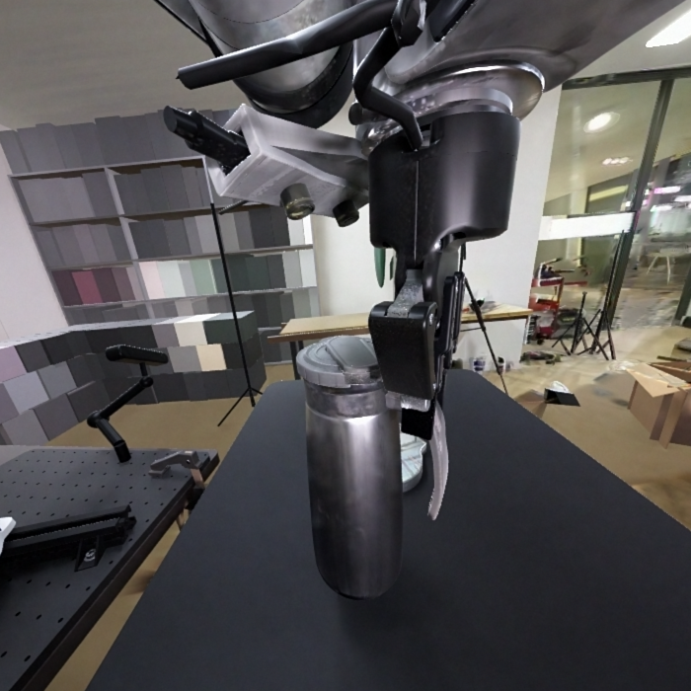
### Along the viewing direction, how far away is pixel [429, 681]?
22 centimeters

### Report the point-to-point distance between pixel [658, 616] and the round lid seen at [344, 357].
41 centimeters

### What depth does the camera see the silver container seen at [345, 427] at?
19 centimeters

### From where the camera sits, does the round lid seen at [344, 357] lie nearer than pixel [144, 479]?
yes

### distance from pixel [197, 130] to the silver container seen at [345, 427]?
18 centimeters

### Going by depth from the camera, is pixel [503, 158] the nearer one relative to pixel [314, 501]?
yes

